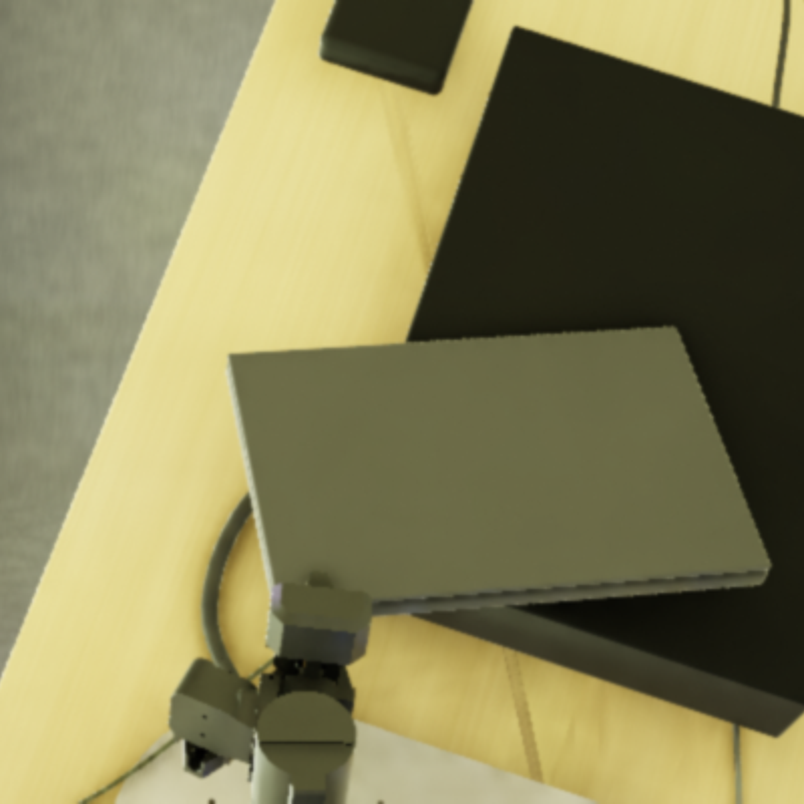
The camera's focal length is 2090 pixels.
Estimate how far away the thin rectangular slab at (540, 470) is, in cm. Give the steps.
Actual size ≈ 34.2 cm
Edges: (249, 488), (729, 459)
Size in pixels = √((729 - 249)² + (488 - 459)²) = 481 px
Depth = focal length × actual size / size in pixels = 2090 × 34.2 / 481 = 148.6 cm
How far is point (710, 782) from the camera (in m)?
1.53
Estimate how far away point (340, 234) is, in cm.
170.2
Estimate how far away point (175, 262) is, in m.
1.68
